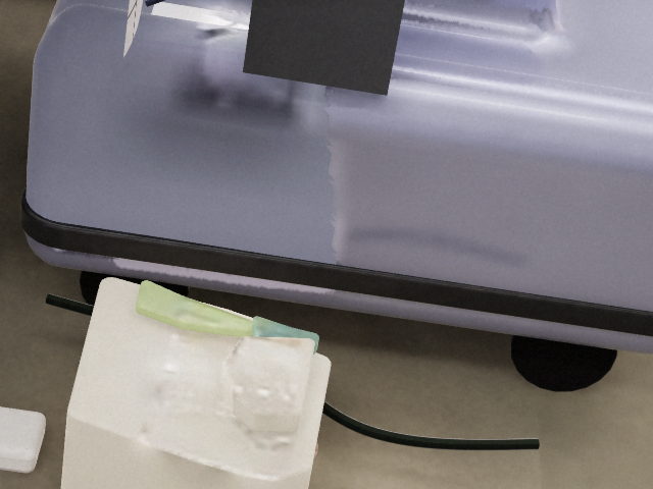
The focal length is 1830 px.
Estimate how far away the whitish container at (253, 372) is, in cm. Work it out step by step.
Actual span ≈ 8.2 cm
Opposite edges: (221, 382), (307, 386)
Span in pixels = √((307 - 221)² + (386 - 382)²) = 86 px
Distance from the camera = focal length · actual span / span in pixels = 1830 · 8.2 / 86 = 174.5 cm
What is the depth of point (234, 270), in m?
1.90
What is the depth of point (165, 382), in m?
1.74
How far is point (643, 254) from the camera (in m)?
1.88
